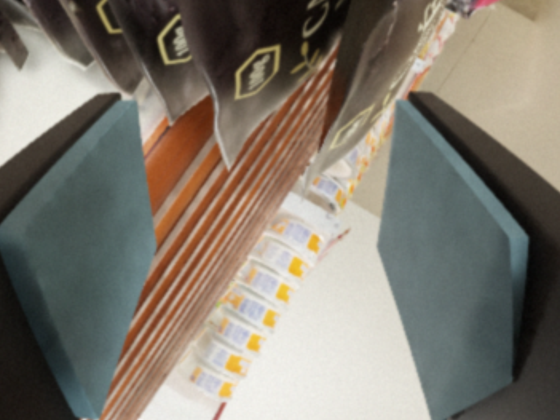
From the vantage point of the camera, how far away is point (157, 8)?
0.117m

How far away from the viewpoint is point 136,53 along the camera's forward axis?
0.122m

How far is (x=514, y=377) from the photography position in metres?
0.035

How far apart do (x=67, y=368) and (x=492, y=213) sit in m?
0.045

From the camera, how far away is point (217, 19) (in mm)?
100

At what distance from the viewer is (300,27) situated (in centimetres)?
12.8

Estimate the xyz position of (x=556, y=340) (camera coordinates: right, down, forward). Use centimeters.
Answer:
(2.2, 1.1, 2.9)

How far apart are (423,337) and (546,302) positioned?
2.5 centimetres

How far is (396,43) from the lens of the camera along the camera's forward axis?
0.093 m

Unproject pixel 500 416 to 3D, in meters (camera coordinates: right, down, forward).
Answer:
(0.021, 0.020, 0.036)

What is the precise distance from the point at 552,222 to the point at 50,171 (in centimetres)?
4.9

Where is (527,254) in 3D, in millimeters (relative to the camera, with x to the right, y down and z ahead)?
(21, 4, 33)

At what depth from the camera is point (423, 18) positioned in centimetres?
10.0

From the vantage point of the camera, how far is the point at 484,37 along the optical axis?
1684mm

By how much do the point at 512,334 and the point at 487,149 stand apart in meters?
0.022

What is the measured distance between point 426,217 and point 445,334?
0.015 metres

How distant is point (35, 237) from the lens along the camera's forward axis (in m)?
0.035

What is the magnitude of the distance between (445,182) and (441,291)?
0.041 ft
